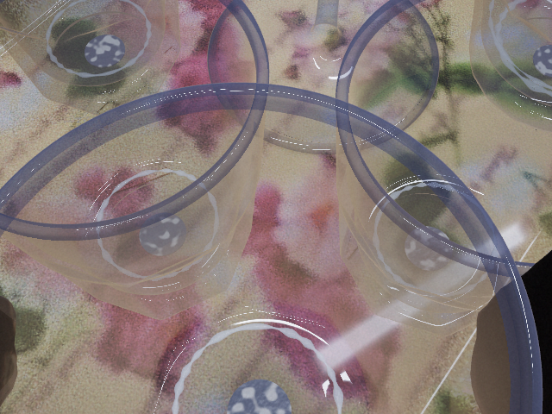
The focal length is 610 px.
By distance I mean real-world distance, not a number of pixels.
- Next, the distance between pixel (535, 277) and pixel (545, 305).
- Somewhere around 0.3 cm.
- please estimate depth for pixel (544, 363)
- Estimated at 6.1 cm.
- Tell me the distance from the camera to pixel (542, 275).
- 6.1 cm.
